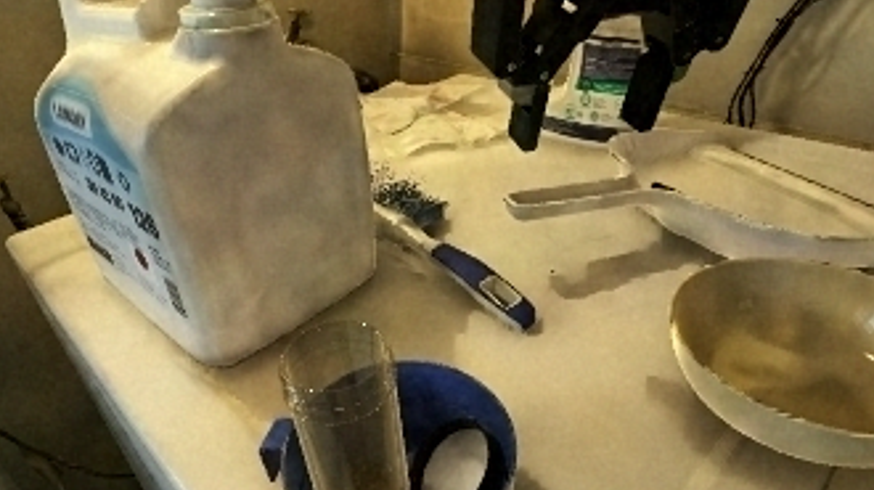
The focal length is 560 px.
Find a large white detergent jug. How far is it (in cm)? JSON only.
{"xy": [205, 245], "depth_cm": 32.0}
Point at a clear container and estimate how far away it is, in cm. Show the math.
Pixel: (369, 472)
Edge pixels: (299, 443), (399, 421)
Apparent size = √((399 − 299)² + (443 − 421)²) = 102 px
Physical size ≈ 4.2 cm
Distance = focal length × physical size ÷ apparent size = 560 × 4.2 ÷ 102 = 23.1 cm
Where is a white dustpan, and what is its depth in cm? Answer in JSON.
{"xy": [787, 221], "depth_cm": 47.4}
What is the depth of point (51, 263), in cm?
50.8
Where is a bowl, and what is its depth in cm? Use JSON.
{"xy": [795, 345], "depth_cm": 34.2}
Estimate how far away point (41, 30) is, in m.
0.734
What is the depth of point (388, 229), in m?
0.482
